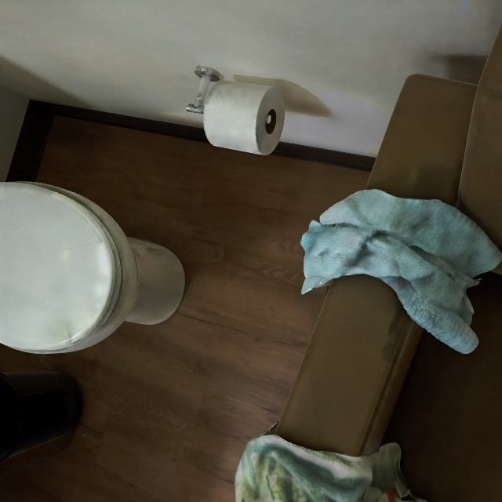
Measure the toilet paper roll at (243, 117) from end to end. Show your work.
Actual span ≈ 15.2 cm
Opposite edges: (204, 112), (283, 122)
Span in the image = √((283 - 204)² + (122 - 112)²) = 80 px
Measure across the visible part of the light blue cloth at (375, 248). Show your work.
Actual span ≈ 20.4 cm
Opposite edges: (309, 224), (474, 285)
Span in the image = √((474 - 309)² + (285 - 224)²) = 176 px
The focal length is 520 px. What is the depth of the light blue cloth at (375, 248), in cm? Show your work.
Distance from the camera = focal length × actual span / span in the image = 520 × 20.4 / 176 = 60.3 cm
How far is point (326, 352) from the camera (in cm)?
61.5
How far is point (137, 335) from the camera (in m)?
1.545
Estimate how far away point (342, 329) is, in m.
0.612
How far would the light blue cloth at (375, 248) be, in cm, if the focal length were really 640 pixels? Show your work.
Distance from the camera = focal length × actual span / span in the image = 640 × 20.4 / 176 = 74.2 cm
